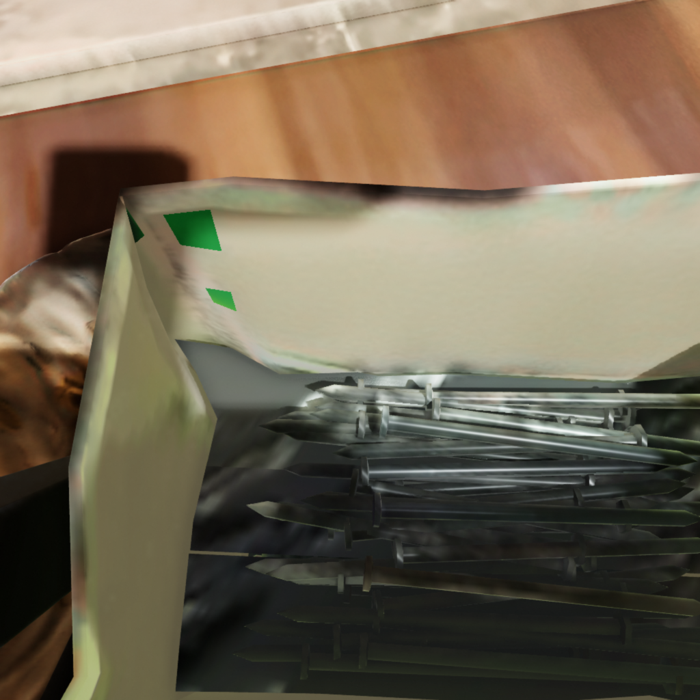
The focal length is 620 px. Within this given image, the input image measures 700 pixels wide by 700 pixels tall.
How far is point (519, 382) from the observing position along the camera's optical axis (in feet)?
0.281

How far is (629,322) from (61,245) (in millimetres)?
194

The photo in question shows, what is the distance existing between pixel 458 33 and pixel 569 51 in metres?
0.046

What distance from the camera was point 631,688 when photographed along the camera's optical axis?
0.070m

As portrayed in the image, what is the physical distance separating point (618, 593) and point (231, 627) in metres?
0.043

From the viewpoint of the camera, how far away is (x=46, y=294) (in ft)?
0.608

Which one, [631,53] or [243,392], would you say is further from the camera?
[631,53]

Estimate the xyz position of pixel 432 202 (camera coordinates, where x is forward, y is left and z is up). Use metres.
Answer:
(0.057, -0.008, 0.013)

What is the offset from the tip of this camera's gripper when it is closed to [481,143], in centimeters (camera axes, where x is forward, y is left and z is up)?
(14.7, -3.3, 9.3)

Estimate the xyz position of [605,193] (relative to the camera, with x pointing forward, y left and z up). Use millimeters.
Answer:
(57, -23, 14)

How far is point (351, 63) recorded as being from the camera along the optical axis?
0.251m

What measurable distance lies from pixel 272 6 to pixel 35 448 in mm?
236

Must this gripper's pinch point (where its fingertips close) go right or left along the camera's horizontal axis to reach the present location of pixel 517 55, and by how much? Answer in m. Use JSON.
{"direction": "right", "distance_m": 0.051}

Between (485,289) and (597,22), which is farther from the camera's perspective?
(597,22)

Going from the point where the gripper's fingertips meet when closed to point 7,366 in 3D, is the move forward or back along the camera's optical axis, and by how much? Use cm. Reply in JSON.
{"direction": "forward", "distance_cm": 9.1}

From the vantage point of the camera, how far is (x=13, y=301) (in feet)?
0.597

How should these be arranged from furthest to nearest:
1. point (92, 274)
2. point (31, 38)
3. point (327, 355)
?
point (31, 38)
point (92, 274)
point (327, 355)

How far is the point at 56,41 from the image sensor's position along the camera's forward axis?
295 millimetres

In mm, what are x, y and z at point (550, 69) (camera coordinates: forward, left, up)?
(250, -80, 112)

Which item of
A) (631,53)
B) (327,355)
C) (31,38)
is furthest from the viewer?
(31,38)

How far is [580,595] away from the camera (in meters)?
0.067

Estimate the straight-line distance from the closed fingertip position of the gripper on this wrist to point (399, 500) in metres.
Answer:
0.017

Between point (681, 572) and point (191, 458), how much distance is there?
0.197ft

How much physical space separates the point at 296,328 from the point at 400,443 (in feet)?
0.062

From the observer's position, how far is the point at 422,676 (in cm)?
7.0

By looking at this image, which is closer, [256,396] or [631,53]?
[256,396]

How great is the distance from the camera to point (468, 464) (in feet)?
0.248
